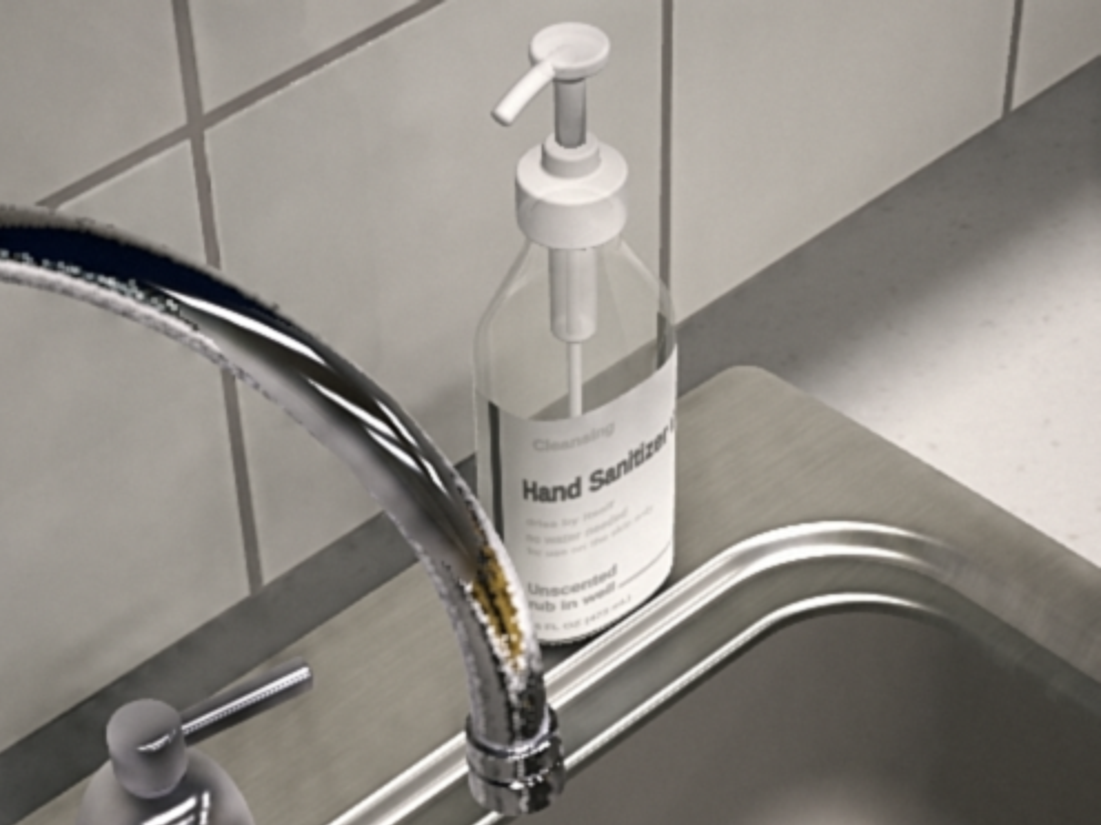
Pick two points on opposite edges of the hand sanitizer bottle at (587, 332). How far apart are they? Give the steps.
Real size ≈ 6.6 cm
Edges: (475, 332), (677, 332)
Apparent size = 677 − 475 = 202 px
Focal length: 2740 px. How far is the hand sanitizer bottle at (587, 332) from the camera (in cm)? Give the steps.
Depth = focal length × real size ÷ apparent size = 2740 × 6.6 ÷ 202 = 89.5 cm
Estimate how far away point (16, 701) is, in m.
0.912
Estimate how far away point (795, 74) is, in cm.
103.0
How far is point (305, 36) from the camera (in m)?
0.844
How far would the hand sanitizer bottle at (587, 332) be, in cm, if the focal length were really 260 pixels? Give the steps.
Depth = focal length × real size ÷ apparent size = 260 × 6.6 ÷ 202 = 8.5 cm
